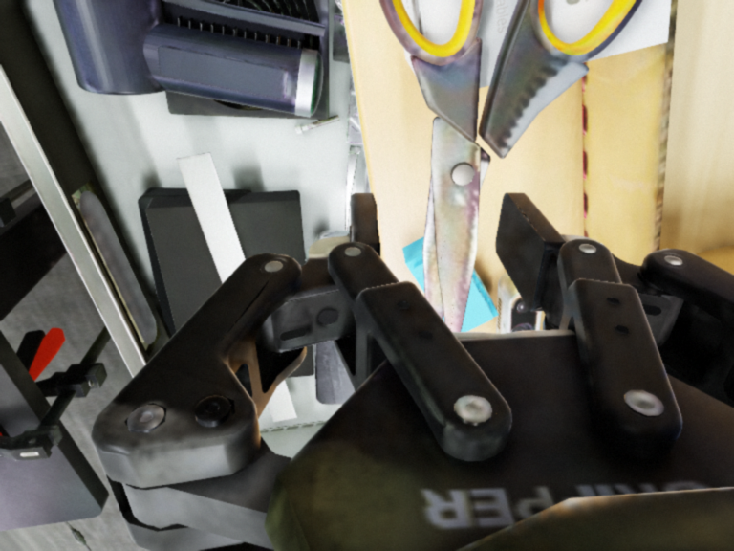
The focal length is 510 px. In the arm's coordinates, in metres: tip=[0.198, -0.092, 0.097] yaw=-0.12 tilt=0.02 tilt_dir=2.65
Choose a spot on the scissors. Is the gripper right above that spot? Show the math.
Scissors: pixel (446, 258)
Going straight down, the gripper lands at: (399, 122)
Error right in the picture ≈ 0.012 m
Error up in the picture ≈ -0.030 m
Picture right, in the arm's axes = (cos(yaw), sin(yaw)) = (cos(-0.12), sin(-0.12)) = (0.993, -0.120)
Picture up, in the arm's axes = (-sin(yaw), cos(yaw)) = (0.120, 0.993)
Move = error right × picture right + error up × picture up = 0.012 × (0.993, -0.120) + (-0.030) × (0.120, 0.993) = (0.008, -0.031) m
Target = tip + move = (0.198, -0.092) + (0.008, -0.031) = (0.206, -0.123) m
Length of the move = √(0.008² + (-0.031)²) = 0.032 m
Lined up (within 0.02 m)? 0.032 ≥ 0.02, so no
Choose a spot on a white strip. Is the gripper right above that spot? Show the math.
White strip: pixel (207, 209)
Going straight down, the gripper lands at: (399, 122)
Error right in the picture ≈ -0.140 m
Error up in the picture ≈ -0.098 m
Picture right, in the arm's axes = (cos(yaw), sin(yaw)) = (cos(-0.12), sin(-0.12)) = (0.993, -0.120)
Picture up, in the arm's axes = (-sin(yaw), cos(yaw)) = (0.120, 0.993)
Move = error right × picture right + error up × picture up = -0.140 × (0.993, -0.120) + (-0.098) × (0.120, 0.993) = (-0.151, -0.081) m
Target = tip + move = (0.198, -0.092) + (-0.151, -0.081) = (0.047, -0.173) m
Length of the move = √((-0.151)² + (-0.081)²) = 0.171 m
Lined up (within 0.02 m)? 0.171 ≥ 0.02, so no
